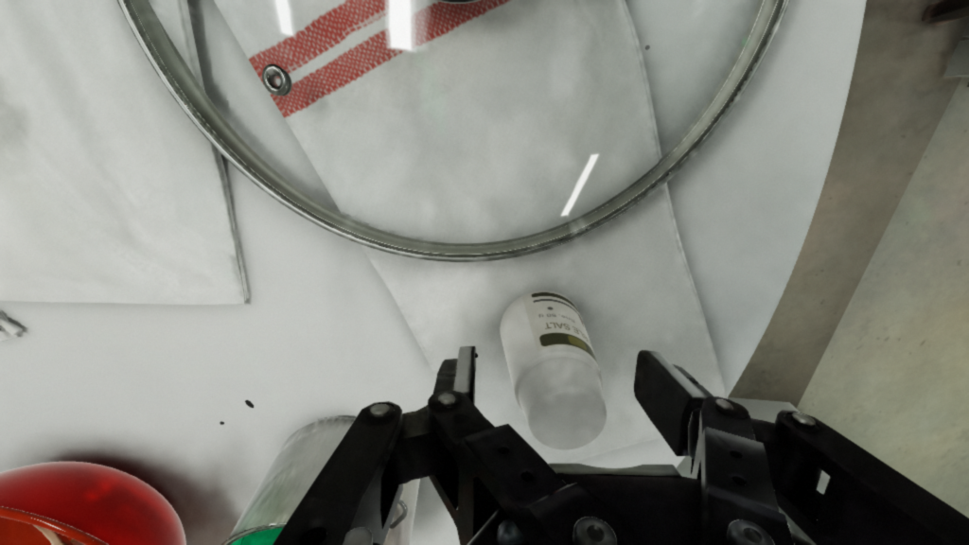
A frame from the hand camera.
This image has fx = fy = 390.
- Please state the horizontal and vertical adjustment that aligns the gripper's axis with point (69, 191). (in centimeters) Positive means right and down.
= [-21.7, -7.1]
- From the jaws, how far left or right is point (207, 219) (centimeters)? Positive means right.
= -15.9
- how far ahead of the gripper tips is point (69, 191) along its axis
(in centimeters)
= 3.1
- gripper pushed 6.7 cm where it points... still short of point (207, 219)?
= Nope
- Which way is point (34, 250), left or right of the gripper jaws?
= left
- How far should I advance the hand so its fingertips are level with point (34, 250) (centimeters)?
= 3.3
